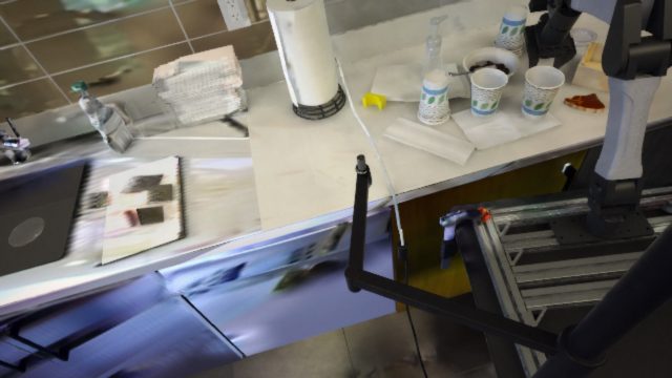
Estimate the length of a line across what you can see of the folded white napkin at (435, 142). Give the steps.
True size ~ 23.4 cm
Endpoints: (389, 126), (470, 154)
Size in pixels = sqrt((470 - 389)**2 + (154 - 126)**2) = 86 px
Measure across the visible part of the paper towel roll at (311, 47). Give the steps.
True size ~ 13.8 cm
Endpoints: (280, 55), (330, 43)
Size in pixels = sqrt((330 - 280)**2 + (55 - 43)**2) = 51 px
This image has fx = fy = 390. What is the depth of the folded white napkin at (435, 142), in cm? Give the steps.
Depth = focal length * true size / size in pixels = 390 * 23.4 / 86 = 106.1 cm
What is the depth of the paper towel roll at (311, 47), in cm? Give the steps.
Depth = focal length * true size / size in pixels = 390 * 13.8 / 51 = 105.5 cm
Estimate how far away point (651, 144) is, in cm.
106.6
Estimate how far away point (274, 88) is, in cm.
129.4
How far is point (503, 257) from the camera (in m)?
0.856
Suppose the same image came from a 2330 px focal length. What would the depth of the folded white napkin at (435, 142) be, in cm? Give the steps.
Depth = focal length * true size / size in pixels = 2330 * 23.4 / 86 = 634.0 cm
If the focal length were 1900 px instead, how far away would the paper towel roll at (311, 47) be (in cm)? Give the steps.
Depth = focal length * true size / size in pixels = 1900 * 13.8 / 51 = 514.1 cm
